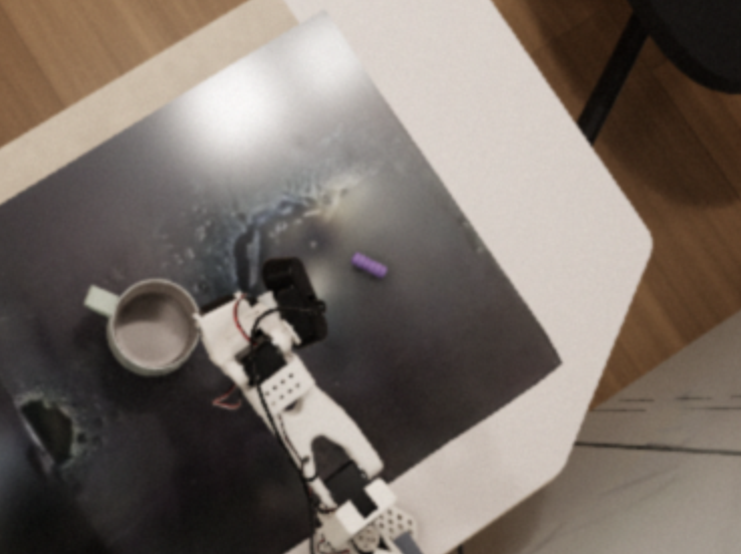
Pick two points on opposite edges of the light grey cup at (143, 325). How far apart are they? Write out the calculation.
Real size ≈ 9.0 cm
Opposite edges: (139, 283), (148, 374)
Size in pixels = √((148 - 139)² + (374 - 283)²) = 91 px
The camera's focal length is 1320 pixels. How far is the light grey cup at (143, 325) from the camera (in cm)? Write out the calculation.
Depth = focal length × real size / size in pixels = 1320 × 9.0 / 91 = 130.5 cm
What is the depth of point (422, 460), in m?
1.349
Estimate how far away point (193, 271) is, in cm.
137.0
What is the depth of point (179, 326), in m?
1.348
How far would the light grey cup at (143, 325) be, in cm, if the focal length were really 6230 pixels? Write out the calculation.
Depth = focal length × real size / size in pixels = 6230 × 9.0 / 91 = 616.2 cm
